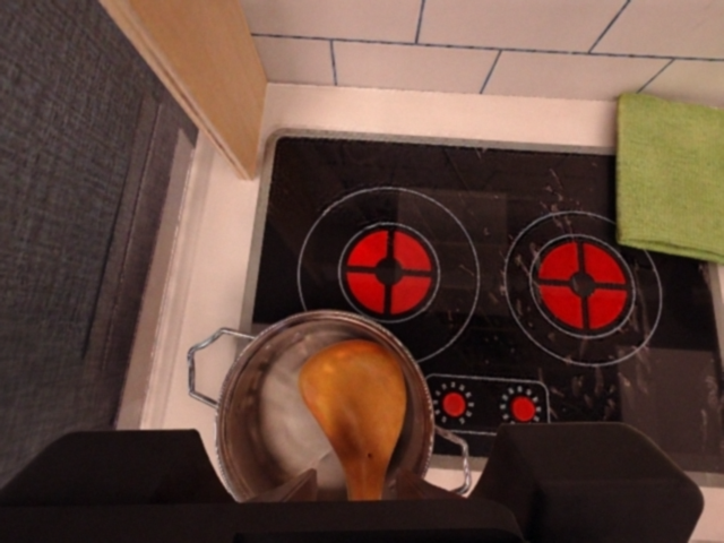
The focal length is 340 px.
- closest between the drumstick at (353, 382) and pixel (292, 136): the drumstick at (353, 382)
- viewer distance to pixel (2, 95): 17.9 cm
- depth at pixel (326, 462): 17.7 cm
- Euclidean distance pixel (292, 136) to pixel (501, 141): 13.5 cm
